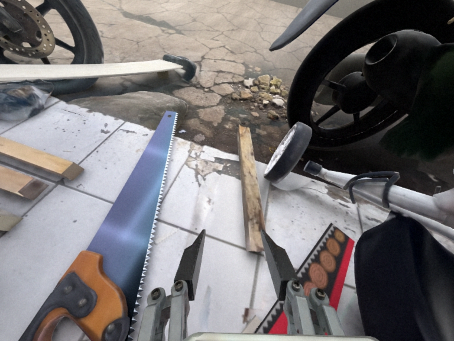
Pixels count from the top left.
- Sideways adjustment for the light wooden strip @ <26, 154> (centimeters)?
= 38.3 left
- Tell me the gap between the fingertips and the wooden stick @ <7, 181>. Measure in centimeters. Digits only.
= 38.6
- In gripper-forward terms, how far away is the light wooden strip @ <26, 154> from the tips (centimeters)? Digits only.
= 13.5
